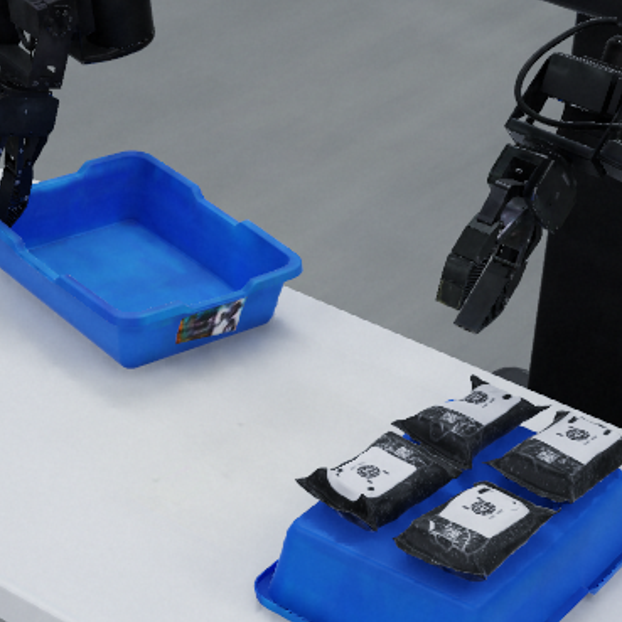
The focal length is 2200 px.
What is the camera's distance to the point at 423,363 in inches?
90.24

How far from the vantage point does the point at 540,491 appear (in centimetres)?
193.3

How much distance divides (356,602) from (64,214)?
748mm

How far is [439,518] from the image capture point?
1867mm

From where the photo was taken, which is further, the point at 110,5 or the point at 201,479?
the point at 110,5

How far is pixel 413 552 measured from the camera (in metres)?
1.844

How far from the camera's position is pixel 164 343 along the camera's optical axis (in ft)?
7.345

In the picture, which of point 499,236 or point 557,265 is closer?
point 499,236

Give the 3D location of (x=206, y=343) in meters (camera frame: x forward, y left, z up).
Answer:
(2.287, 0.109, -0.033)

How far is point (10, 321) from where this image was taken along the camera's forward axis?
2.308 metres

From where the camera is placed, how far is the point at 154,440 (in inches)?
84.03

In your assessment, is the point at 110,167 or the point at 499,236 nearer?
the point at 499,236

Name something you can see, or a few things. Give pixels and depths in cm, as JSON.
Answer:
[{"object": "black packet", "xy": [496, 531], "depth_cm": 185.3}]

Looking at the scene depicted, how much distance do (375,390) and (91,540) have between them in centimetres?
38.6

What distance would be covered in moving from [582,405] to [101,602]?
3.252 ft

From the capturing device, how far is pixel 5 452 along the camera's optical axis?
209.9 centimetres

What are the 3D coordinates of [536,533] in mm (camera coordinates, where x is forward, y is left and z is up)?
(1908, -194, -192)

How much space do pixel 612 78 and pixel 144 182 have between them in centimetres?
64.9
